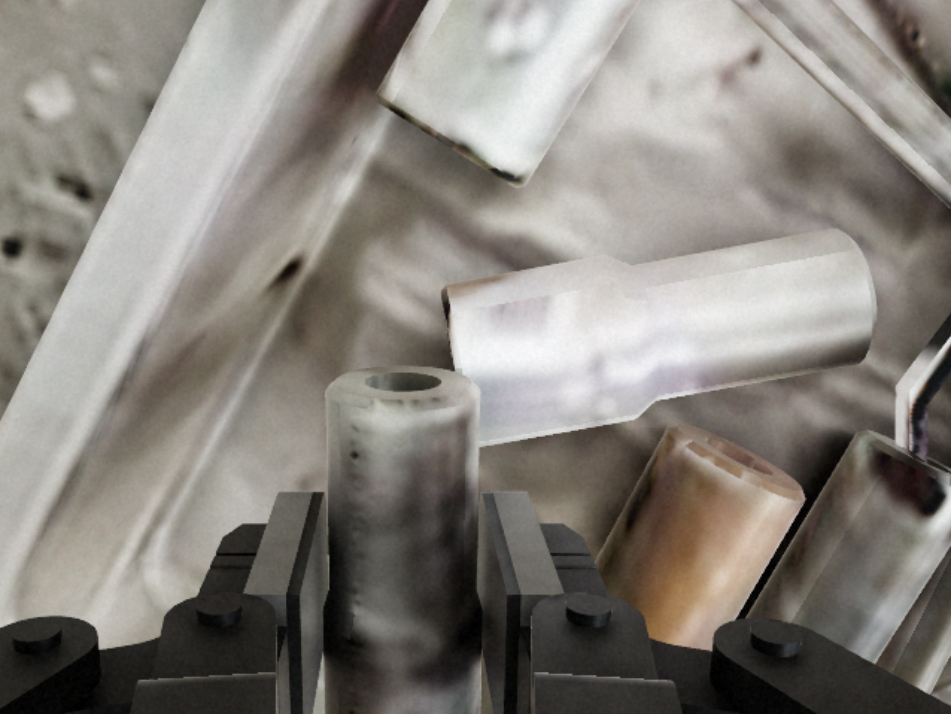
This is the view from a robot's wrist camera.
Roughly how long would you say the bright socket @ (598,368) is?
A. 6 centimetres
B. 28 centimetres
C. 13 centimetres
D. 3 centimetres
A. 6 centimetres
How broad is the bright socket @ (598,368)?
2 centimetres
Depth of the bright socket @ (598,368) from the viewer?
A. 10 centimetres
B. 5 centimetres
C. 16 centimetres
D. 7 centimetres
C. 16 centimetres
